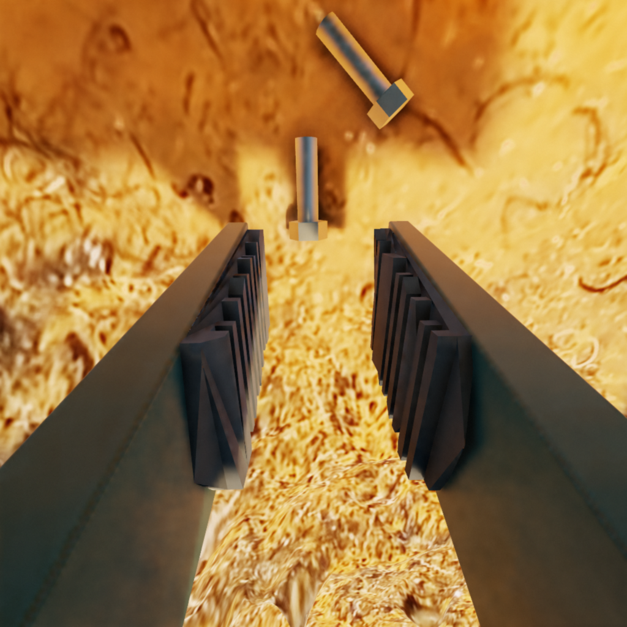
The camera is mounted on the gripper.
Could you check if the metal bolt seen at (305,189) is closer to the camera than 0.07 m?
No.
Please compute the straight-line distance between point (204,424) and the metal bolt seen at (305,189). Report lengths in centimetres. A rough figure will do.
I'd say 8 cm.
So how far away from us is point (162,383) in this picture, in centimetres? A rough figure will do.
Point (162,383) sits about 3 cm away.
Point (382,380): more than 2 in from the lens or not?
Yes.
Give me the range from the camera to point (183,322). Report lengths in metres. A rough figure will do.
Maybe 0.04 m.
